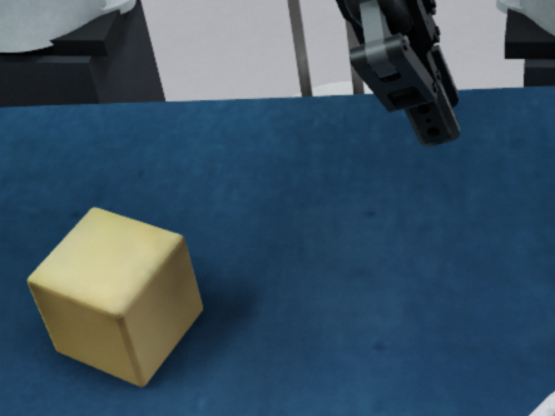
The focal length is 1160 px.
How far away from the viewer does the yellow cube at (105, 308) sit in centimetres?
~67.4 centimeters
need distance the yellow cube at (105, 308) to the spot at pixel (117, 99)
Answer in centimetres.
~41.2 centimeters
Give me the range from the camera to the spot at pixel (373, 55). Answer in centimetres.
~53.1 centimeters
What's the camera depth reading for the spot at pixel (127, 54) in centimetres?
~107.2 centimeters
